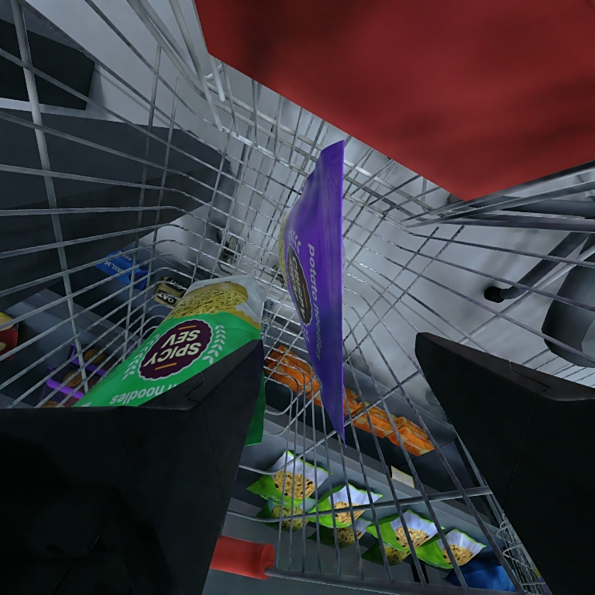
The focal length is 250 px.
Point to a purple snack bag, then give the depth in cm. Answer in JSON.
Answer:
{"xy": [314, 265], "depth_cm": 16.8}

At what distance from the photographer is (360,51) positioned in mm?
147

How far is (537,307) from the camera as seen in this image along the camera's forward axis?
966 millimetres

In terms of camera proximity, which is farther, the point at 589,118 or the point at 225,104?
the point at 225,104

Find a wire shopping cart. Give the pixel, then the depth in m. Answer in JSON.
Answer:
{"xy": [517, 65], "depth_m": 0.121}

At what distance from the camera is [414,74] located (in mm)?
147

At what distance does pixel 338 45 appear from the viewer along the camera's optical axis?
5.87 inches

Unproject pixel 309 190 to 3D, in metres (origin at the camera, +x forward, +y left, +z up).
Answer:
(0.167, -0.008, 0.072)

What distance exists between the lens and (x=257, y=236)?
0.888 metres

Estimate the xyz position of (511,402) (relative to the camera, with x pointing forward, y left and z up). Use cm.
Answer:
(6.1, -5.2, -2.6)

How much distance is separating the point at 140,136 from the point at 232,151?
1.049 feet

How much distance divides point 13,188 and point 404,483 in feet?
3.419

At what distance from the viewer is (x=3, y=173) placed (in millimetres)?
232

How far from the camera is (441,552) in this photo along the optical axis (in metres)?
0.830

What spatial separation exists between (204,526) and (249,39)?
0.850 feet

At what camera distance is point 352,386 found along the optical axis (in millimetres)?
1061

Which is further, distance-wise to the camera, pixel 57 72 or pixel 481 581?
pixel 481 581

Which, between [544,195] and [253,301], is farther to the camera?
[253,301]

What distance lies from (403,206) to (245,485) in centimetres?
100.9
